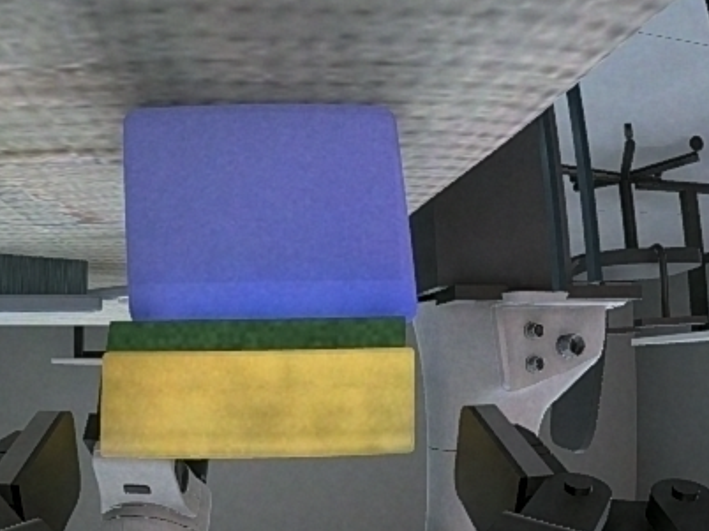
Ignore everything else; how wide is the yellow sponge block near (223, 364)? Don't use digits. thirty millimetres
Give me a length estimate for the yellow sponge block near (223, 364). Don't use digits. sixty-seven millimetres
